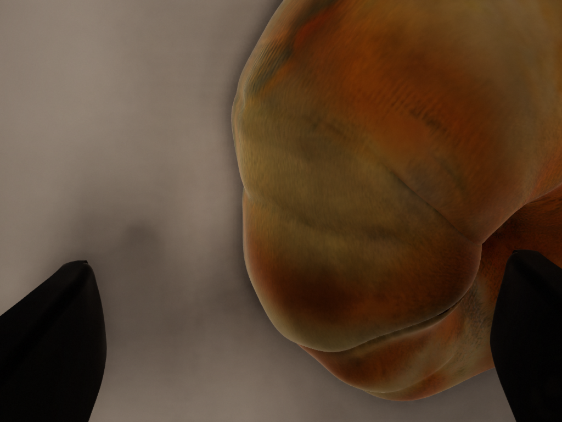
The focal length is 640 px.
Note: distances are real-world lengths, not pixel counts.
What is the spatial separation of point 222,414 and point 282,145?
9.1cm

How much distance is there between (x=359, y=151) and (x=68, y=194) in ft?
0.238

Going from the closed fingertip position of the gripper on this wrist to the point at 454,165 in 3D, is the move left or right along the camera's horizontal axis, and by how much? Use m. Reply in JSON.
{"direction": "right", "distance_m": 0.024}

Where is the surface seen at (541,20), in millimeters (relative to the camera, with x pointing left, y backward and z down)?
(-44, -107, -32)

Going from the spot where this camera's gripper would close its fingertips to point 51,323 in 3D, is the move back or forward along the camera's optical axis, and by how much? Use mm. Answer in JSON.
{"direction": "back", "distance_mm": 24}

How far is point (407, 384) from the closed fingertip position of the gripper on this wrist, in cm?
4.4

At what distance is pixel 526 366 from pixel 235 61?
0.084 m

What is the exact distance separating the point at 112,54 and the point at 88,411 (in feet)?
0.236

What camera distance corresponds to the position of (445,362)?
0.146 meters

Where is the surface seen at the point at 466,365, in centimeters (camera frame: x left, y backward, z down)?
(-4.5, -15.4, 3.7)

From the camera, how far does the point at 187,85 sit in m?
0.140

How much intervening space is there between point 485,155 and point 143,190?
0.257 feet

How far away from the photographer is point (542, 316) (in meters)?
0.098

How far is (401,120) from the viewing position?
0.330 ft

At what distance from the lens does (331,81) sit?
0.105 metres

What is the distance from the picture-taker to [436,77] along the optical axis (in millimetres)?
99

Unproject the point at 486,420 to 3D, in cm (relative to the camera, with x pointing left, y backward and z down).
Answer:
(-6.1, -19.1, 6.2)

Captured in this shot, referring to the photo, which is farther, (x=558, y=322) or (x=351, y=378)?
(x=351, y=378)

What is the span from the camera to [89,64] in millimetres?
135

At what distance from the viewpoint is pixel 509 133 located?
104 millimetres

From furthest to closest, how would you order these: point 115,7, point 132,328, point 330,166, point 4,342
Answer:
point 132,328 > point 115,7 > point 330,166 > point 4,342

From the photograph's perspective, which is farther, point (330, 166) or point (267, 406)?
point (267, 406)

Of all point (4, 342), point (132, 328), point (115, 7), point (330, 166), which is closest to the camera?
point (4, 342)

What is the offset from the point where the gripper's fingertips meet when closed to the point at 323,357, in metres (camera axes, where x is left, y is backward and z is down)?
(-0.006, -0.022, 0.016)

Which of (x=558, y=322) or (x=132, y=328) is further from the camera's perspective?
(x=132, y=328)

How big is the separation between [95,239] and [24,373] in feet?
0.217

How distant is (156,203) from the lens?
14.9 centimetres
